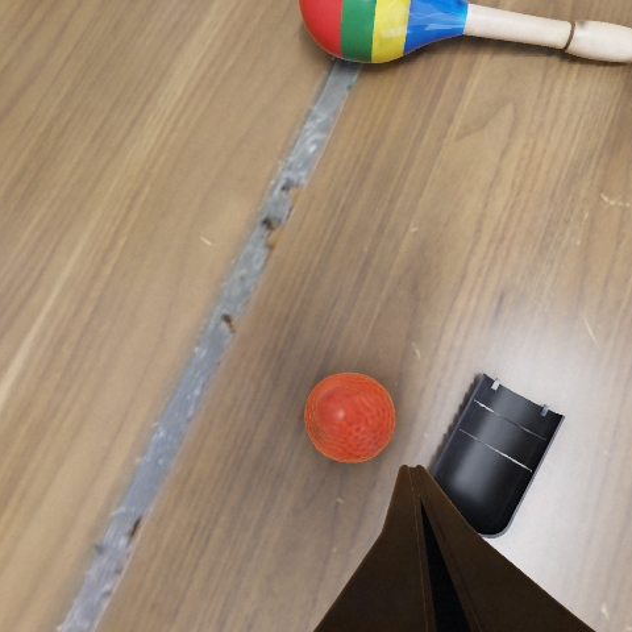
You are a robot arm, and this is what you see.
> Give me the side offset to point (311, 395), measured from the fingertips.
left: 3.9 centimeters
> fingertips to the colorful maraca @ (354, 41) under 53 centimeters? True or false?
true
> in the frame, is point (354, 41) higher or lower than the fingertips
higher
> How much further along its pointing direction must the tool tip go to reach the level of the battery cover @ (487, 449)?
6.5 centimeters
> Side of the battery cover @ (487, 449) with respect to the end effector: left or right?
right
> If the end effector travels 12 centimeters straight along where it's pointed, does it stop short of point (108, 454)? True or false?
false
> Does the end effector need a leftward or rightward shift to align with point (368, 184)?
left
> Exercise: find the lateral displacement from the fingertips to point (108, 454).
left: 14.9 centimeters
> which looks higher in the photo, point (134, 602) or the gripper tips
the gripper tips
